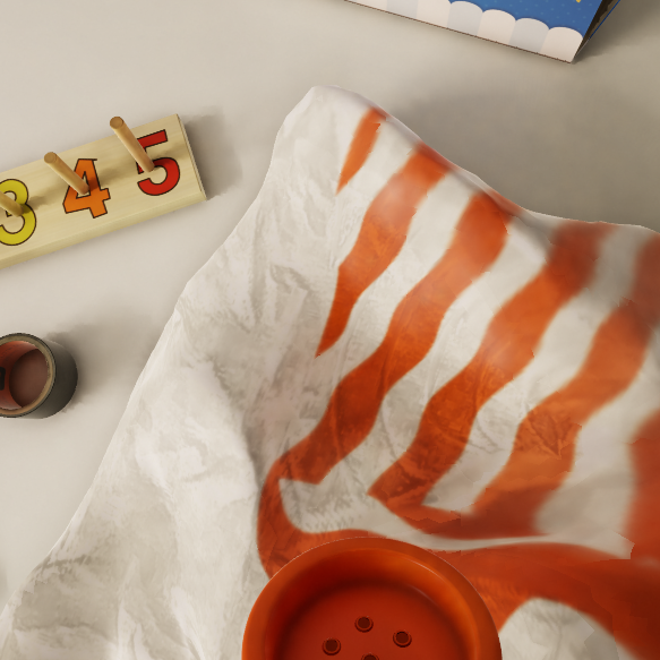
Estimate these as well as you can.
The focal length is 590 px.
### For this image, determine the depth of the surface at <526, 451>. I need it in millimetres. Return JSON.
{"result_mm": 272}

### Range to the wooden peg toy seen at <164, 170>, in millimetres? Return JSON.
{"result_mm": 351}

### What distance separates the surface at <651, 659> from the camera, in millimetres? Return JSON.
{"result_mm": 171}

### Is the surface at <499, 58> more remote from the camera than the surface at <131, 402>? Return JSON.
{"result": true}

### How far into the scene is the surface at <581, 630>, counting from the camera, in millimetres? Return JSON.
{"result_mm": 175}

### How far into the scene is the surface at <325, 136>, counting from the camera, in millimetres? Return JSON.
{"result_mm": 303}

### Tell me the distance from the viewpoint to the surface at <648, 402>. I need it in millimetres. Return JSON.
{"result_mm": 261}

